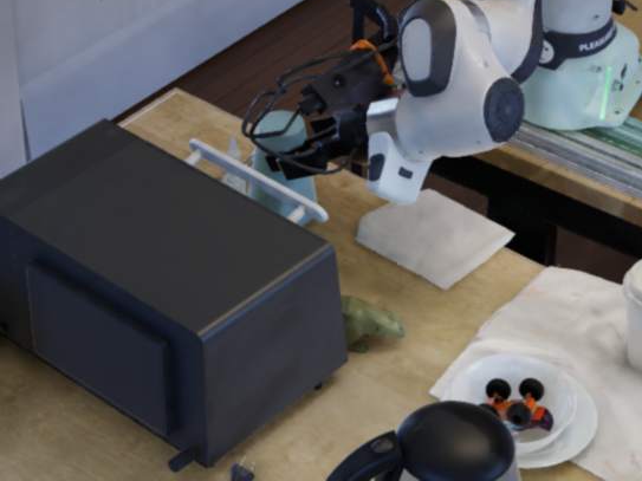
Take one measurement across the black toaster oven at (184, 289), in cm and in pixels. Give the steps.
Physical size ~ 40.2 cm
Edge pixels: (25, 163), (310, 389)
Size in pixels = sqrt((310 - 25)**2 + (389 - 163)**2) = 364 px
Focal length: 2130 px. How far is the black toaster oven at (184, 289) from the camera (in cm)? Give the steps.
Distance from the camera = focal length * physical size / size in pixels = 2130 * 40.2 / 364 = 235.2 cm
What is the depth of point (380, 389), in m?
2.38
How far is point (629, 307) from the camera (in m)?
2.36
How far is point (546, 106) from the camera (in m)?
2.79
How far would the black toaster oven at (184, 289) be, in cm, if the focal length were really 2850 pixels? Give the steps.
Distance from the camera = focal length * physical size / size in pixels = 2850 * 40.2 / 364 = 314.8 cm
